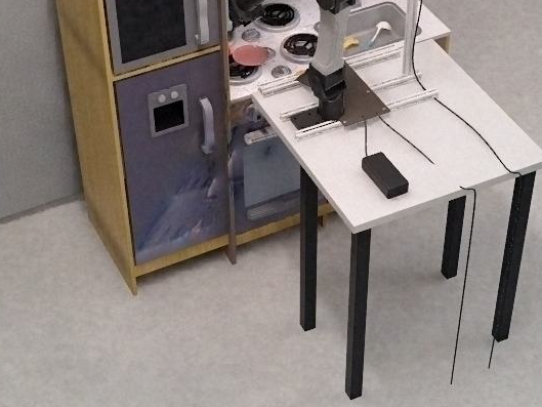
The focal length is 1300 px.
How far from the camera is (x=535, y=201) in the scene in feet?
13.143

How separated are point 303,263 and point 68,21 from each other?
889mm

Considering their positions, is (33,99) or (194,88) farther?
(33,99)

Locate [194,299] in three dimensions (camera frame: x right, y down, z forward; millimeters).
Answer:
(-220, 276, 3716)

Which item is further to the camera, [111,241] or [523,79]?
[523,79]

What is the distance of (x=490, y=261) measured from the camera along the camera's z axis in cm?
381.5

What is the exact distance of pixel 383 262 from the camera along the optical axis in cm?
381.7

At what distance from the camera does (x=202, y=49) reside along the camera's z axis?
3290mm

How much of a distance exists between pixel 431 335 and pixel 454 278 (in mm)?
237

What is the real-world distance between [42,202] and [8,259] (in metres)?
0.222

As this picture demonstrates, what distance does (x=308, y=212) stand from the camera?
3.317m

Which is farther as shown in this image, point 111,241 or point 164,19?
point 111,241

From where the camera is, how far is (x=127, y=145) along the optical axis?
3365 millimetres

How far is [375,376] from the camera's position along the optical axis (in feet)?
11.478

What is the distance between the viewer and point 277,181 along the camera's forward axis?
3711 millimetres

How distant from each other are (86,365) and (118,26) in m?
0.974

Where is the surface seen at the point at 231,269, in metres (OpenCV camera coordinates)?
(-0.117, 0.192, 3.806)
